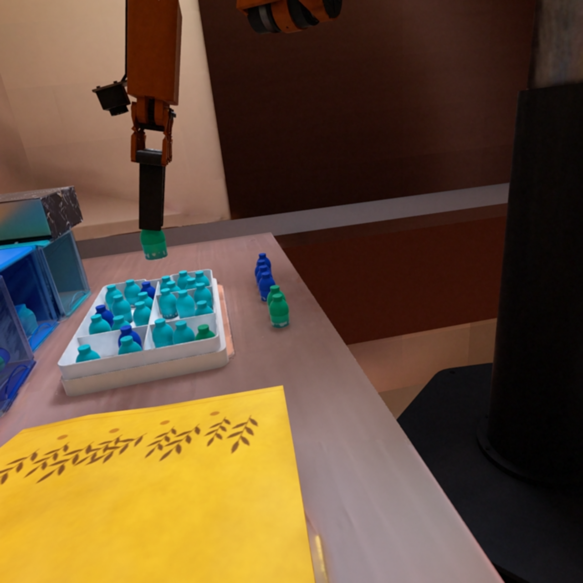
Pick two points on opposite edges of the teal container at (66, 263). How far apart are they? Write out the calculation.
Actual size ≈ 12.1 cm
Opposite edges: (37, 241), (60, 320)
Size in the image = sqrt((60 - 37)^2 + (320 - 241)^2) = 82 px
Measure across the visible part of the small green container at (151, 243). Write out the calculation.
Actual size ≈ 2.4 cm
Opposite edges: (142, 245), (165, 242)
Size in the image = sqrt((165 - 142)^2 + (245 - 242)^2) = 23 px
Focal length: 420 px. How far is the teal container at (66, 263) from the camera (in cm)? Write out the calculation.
Distance = focal length * actual size / size in the image = 420 * 12.1 / 82 = 62.0 cm
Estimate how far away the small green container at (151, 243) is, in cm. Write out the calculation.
Distance = focal length * actual size / size in the image = 420 * 2.4 / 23 = 43.8 cm
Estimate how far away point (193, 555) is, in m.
0.168
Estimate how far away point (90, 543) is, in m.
0.174
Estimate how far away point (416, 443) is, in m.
0.781
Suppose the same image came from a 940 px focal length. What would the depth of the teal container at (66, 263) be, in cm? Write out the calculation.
Distance = focal length * actual size / size in the image = 940 * 12.1 / 82 = 138.7 cm
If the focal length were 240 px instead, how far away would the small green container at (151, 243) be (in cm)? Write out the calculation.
Distance = focal length * actual size / size in the image = 240 * 2.4 / 23 = 25.0 cm
